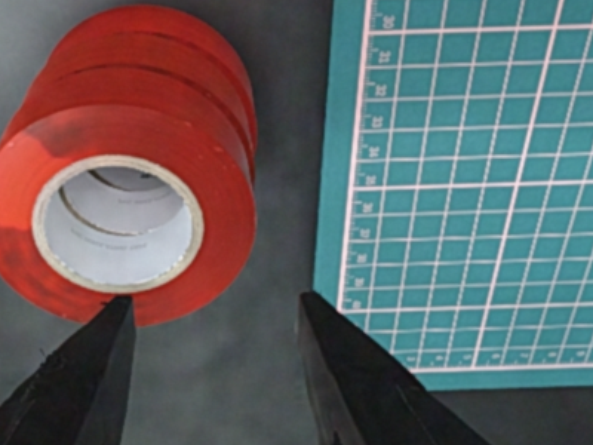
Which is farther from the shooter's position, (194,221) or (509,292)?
(509,292)

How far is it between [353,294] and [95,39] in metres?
0.12

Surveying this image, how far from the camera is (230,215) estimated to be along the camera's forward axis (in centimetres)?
15.6

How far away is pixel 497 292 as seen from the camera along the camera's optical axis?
0.835 ft

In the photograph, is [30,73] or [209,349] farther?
[209,349]

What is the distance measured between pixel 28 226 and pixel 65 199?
0.066ft

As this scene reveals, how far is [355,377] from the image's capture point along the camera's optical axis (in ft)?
0.38

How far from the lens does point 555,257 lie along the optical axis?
248 millimetres

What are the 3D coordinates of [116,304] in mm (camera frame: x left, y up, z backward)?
(34, -16, -135)

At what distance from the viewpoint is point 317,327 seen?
0.13 m

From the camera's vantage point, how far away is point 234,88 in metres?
0.18

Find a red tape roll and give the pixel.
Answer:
(94,111)

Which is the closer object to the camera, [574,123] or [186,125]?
[186,125]

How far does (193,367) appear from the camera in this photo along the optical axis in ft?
0.87

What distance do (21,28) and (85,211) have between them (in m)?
0.05

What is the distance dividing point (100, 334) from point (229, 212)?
0.140ft

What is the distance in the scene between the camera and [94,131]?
5.48 inches

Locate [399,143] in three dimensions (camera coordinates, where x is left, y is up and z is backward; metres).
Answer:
(-0.029, 0.023, -0.213)
